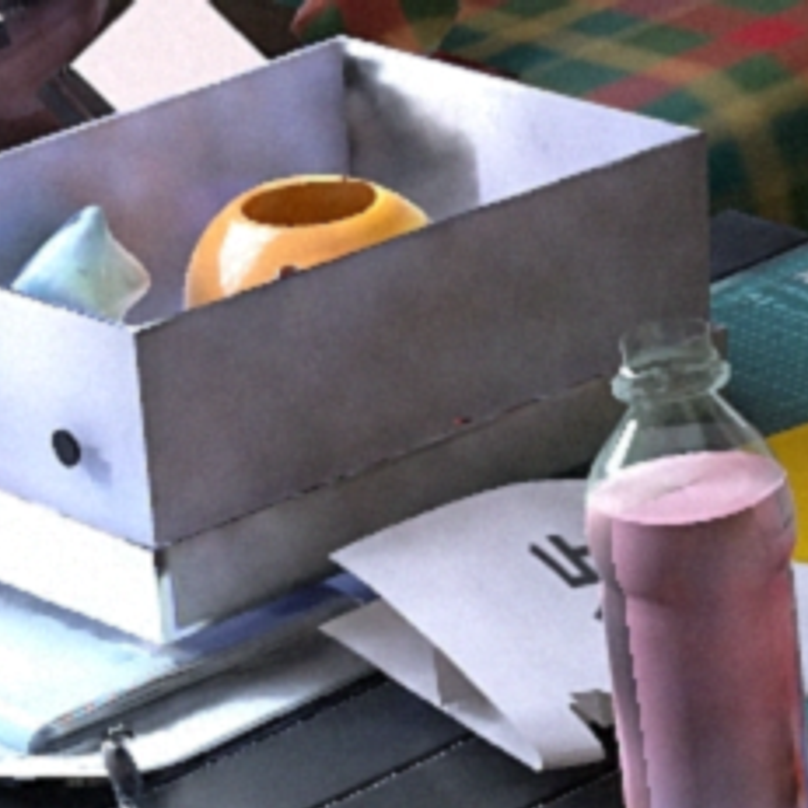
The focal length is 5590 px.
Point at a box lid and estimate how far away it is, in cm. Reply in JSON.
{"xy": [582, 417], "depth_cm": 206.1}
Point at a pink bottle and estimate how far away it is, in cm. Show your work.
Location: (715, 498)
Edge pixels: (609, 662), (800, 642)
Size in pixels = √((800 - 609)² + (662 - 642)²) = 192 px
True size ≈ 5.8 cm
Depth = focal length × true size / size in pixels = 5590 × 5.8 / 192 = 168.9 cm
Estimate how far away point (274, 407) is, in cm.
196.9
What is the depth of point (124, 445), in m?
1.946
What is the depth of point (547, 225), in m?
2.030
